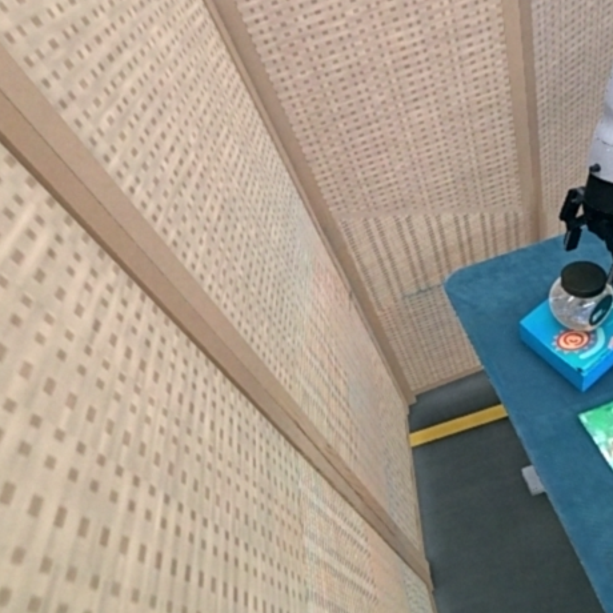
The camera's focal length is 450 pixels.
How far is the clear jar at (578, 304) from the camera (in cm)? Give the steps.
Physical span ≈ 9.7 cm
Endpoints: (549, 301), (610, 309)
Span in pixels = √((610 − 549)² + (309 − 301)²) = 62 px
Distance from the camera = focal length × physical span ÷ span in pixels = 450 × 9.7 ÷ 62 = 70.4 cm
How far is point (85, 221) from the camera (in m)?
0.33
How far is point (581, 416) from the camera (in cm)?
70.2
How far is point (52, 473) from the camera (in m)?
0.24
